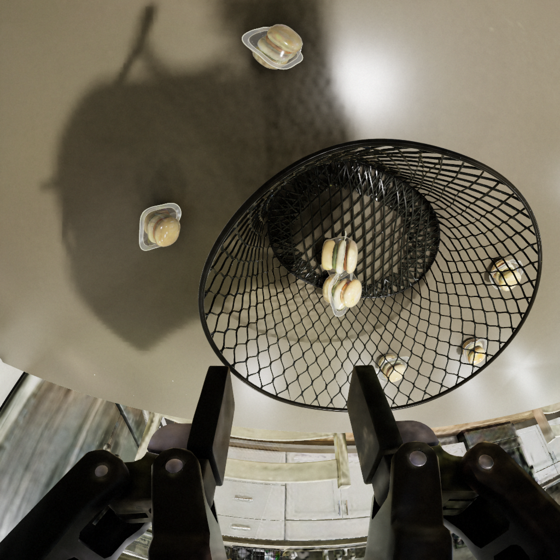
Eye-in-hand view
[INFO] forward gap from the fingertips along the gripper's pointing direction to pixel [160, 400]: 20 centimetres
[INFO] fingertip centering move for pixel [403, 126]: 9 centimetres right / 12 centimetres up
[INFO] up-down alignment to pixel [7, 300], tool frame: 6 centimetres down
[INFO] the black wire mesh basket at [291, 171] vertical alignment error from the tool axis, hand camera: 7 centimetres up
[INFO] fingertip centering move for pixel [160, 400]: 18 centimetres left / 23 centimetres down
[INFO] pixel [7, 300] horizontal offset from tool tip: 41 centimetres left
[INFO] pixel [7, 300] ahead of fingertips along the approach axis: 18 centimetres
